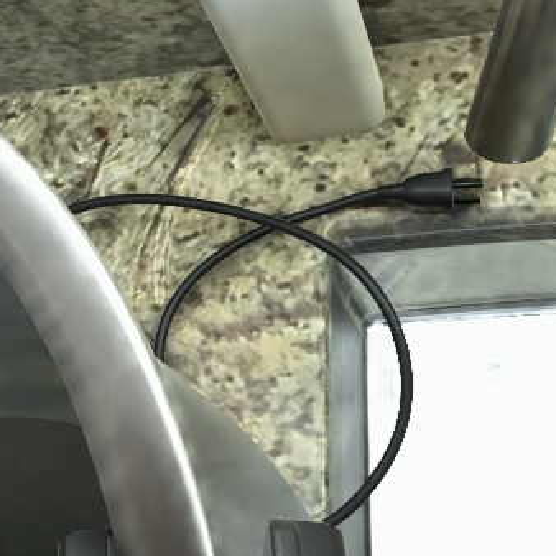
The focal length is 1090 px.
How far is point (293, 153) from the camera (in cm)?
69.4
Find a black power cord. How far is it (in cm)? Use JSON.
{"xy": [436, 189], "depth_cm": 63.0}
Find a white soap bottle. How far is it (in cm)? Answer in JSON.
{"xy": [321, 41], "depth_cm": 58.6}
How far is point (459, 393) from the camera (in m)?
0.757
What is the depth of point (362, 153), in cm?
67.7
